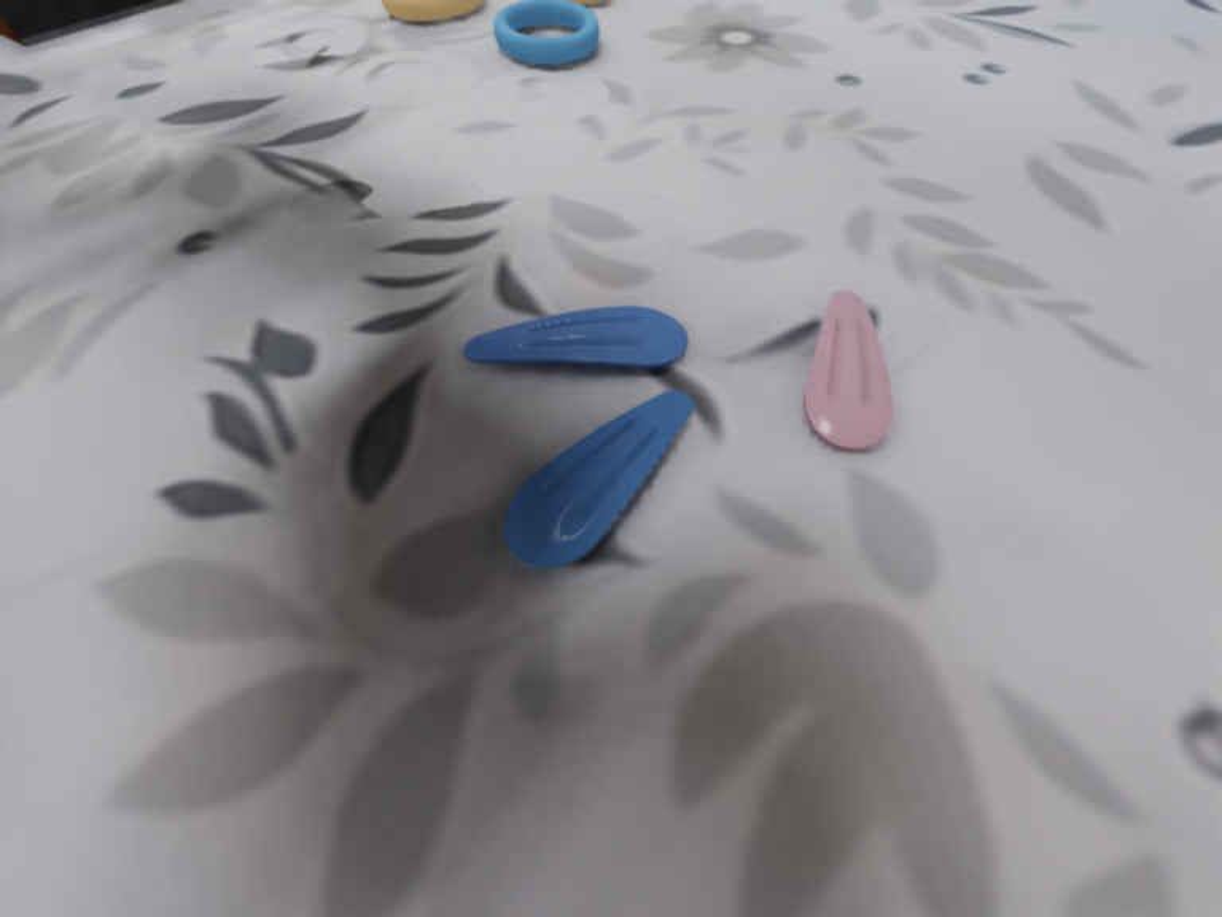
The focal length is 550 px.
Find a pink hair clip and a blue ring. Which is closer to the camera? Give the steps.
Pink hair clip: at (845, 335), depth ≈ 11.1 cm
Blue ring: at (578, 45), depth ≈ 18.9 cm
Compare the depths: 11.1 < 18.9
Closer: pink hair clip
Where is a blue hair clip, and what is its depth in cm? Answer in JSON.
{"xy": [567, 508], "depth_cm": 8.8}
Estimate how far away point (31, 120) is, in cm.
16.6
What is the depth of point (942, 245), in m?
0.136
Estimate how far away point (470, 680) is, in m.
0.077
